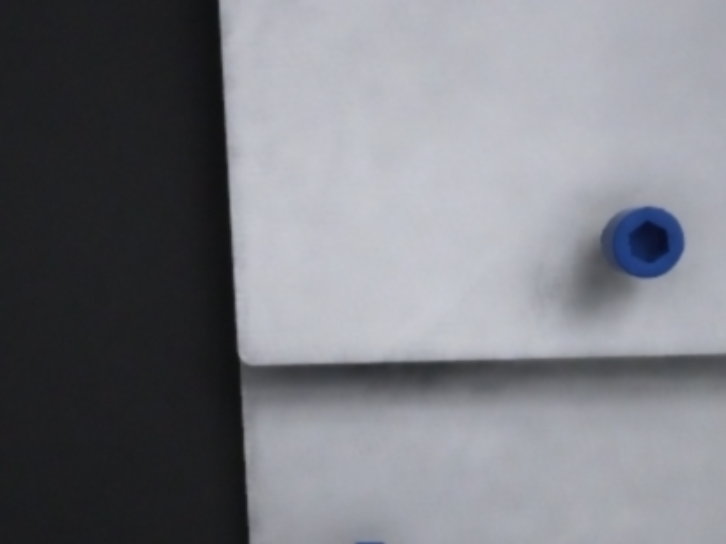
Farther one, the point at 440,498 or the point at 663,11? the point at 440,498
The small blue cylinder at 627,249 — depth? 126 mm
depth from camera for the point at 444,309 142 mm
